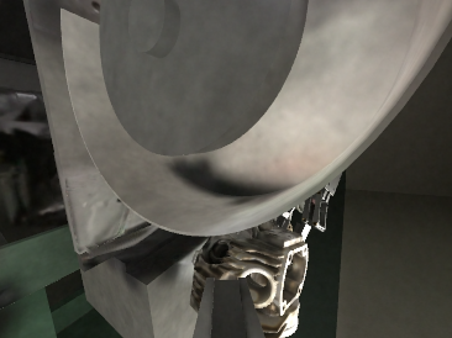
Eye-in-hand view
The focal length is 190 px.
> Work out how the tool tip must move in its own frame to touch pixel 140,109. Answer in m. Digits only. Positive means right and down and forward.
[-0.052, -0.108, 0.013]
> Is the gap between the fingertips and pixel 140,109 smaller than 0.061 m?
No.
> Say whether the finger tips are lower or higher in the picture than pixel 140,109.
Lower.
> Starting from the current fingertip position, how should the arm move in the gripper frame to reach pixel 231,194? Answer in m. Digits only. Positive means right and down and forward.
[0.006, -0.049, 0.052]
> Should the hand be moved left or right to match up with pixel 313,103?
right
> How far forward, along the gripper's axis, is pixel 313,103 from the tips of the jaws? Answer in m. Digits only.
0.011
